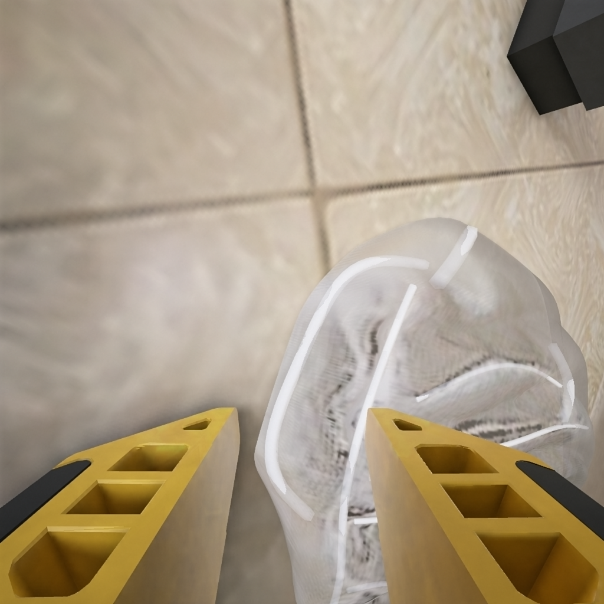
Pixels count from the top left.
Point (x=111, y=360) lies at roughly 0.08 meters from the camera.
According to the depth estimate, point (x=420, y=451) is 0.07 meters from the camera.
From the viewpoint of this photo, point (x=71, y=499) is 0.05 meters away.
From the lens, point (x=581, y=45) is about 0.14 meters away.
